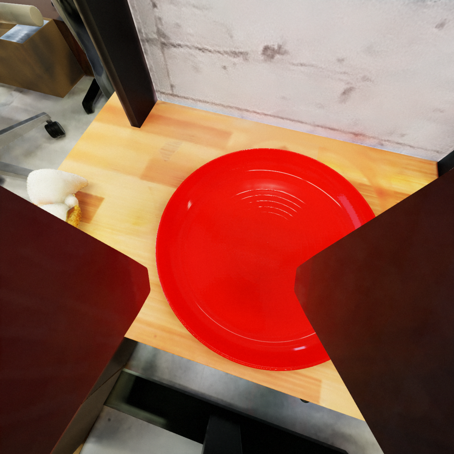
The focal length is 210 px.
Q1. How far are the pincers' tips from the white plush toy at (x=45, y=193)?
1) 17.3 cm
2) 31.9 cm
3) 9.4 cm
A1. 1

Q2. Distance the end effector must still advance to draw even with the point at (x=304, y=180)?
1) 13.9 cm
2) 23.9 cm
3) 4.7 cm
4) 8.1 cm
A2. 1

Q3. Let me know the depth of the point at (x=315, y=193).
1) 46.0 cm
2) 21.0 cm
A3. 2

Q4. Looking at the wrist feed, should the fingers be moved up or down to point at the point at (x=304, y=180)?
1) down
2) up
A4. 2

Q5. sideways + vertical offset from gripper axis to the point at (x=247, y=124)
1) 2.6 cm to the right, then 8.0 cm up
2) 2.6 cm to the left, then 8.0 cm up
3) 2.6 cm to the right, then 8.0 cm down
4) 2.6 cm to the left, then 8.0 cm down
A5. 1

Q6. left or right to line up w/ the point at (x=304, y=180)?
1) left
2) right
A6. 2

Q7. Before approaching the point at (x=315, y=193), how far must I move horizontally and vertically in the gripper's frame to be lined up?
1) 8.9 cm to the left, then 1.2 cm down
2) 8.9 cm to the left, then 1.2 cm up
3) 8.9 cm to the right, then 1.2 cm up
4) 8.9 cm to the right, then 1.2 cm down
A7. 3

